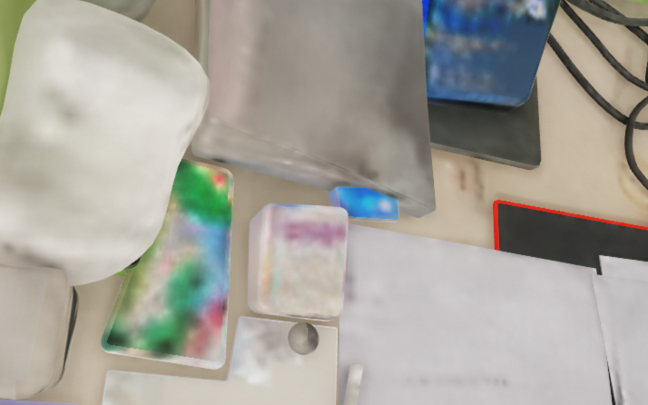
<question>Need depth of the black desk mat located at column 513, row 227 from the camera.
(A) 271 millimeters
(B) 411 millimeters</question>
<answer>B</answer>
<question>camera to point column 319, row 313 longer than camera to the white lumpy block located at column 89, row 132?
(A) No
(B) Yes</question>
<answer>B</answer>
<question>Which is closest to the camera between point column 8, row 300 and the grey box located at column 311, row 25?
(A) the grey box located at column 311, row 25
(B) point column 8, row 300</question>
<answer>B</answer>
